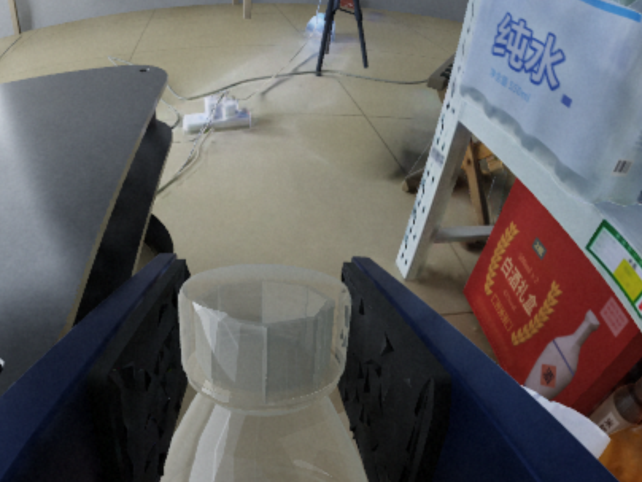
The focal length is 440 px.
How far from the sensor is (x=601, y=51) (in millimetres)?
313

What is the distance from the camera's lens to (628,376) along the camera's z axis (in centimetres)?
52.1

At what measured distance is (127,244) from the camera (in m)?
0.383

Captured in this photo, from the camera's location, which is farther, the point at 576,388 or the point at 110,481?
the point at 576,388

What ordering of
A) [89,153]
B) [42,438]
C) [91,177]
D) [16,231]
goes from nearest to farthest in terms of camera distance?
[42,438], [16,231], [91,177], [89,153]

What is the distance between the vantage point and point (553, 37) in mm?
364

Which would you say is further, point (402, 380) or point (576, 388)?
point (576, 388)

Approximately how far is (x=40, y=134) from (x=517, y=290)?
2.218 feet

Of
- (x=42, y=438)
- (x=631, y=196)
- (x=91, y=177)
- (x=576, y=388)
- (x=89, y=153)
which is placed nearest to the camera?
(x=42, y=438)

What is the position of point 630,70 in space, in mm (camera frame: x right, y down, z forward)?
(259, -154, 296)

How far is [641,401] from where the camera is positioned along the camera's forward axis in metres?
0.472

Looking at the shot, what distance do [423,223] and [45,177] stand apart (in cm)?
57.7

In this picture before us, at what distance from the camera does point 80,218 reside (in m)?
0.278

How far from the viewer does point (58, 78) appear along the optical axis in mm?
504

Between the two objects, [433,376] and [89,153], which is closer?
[433,376]

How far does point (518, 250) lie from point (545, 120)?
0.984 ft

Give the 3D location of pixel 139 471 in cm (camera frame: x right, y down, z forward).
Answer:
(-2.1, 2.6, 4.2)

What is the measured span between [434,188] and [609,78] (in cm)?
38.9

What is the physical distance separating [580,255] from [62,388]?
2.000 feet

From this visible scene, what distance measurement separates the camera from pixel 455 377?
0.040m

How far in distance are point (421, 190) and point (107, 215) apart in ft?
1.798

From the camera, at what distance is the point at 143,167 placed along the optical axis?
0.486 m

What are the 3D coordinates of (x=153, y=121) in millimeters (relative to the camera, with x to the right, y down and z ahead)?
(-222, -170, 563)
